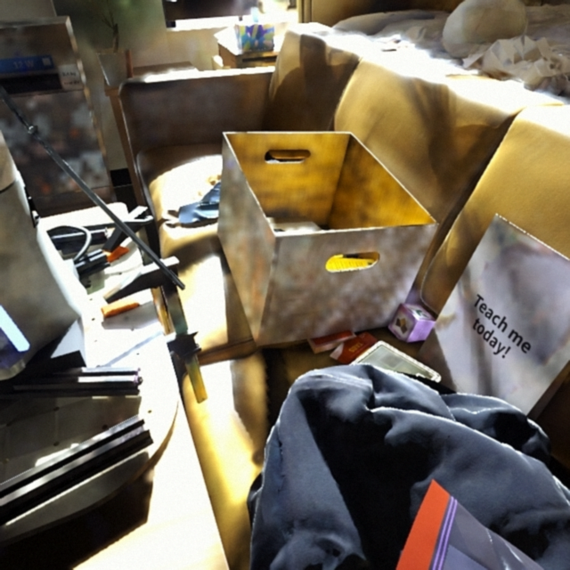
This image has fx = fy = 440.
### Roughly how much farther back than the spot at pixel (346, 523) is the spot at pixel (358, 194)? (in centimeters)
56.7 centimeters

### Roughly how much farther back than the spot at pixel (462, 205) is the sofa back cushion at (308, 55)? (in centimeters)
56.5 centimeters

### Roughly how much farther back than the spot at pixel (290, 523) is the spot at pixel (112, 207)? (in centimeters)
26.2 centimeters

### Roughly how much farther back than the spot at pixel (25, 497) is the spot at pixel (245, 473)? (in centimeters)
33.0 centimeters

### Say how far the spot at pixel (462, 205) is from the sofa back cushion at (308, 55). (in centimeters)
85.0 centimeters

